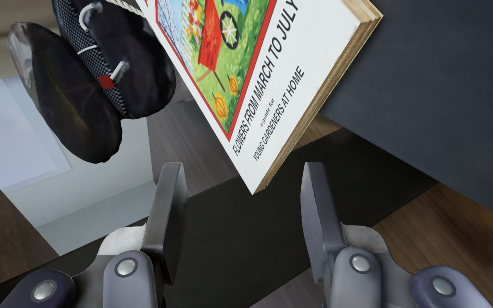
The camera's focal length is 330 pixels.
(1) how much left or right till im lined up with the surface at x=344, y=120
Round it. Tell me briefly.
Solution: Should be 4 centimeters to the right.
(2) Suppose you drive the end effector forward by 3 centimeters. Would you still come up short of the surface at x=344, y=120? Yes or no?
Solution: no
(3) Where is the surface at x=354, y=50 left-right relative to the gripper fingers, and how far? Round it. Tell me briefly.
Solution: It comes to 3 centimeters to the right.
